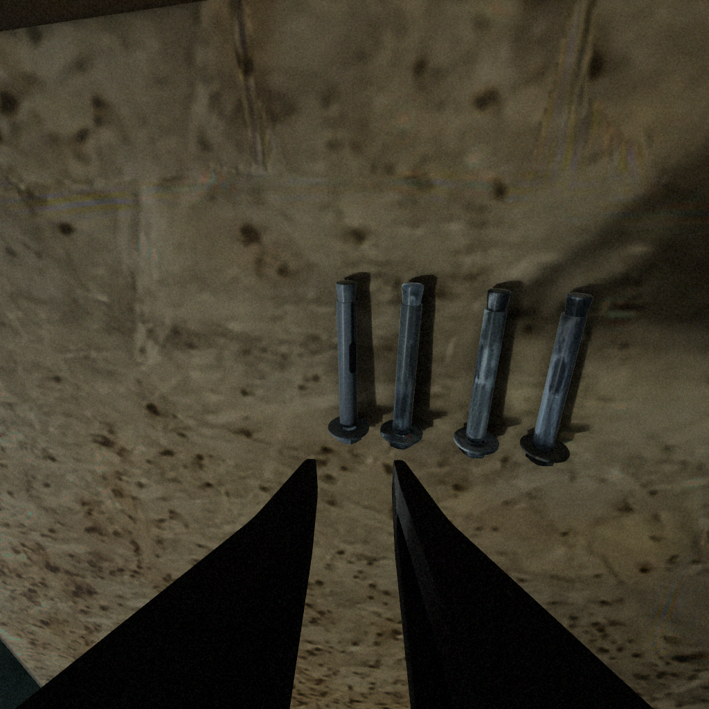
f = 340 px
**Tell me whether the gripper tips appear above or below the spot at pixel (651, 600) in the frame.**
In the frame, the gripper tips are above the spot at pixel (651, 600).

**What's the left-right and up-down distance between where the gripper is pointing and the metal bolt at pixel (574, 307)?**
Slide 90 mm to the right and 35 mm up.

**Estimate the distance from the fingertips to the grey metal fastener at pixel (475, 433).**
About 89 mm from the grey metal fastener at pixel (475, 433).

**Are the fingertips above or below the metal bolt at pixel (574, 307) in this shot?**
The fingertips appear below the metal bolt at pixel (574, 307) in the shot.

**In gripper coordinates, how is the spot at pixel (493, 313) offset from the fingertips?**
You'd move 58 mm to the right, 31 mm up and 64 mm forward.

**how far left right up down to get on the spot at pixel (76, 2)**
Adjust 99 mm to the left and 139 mm up.

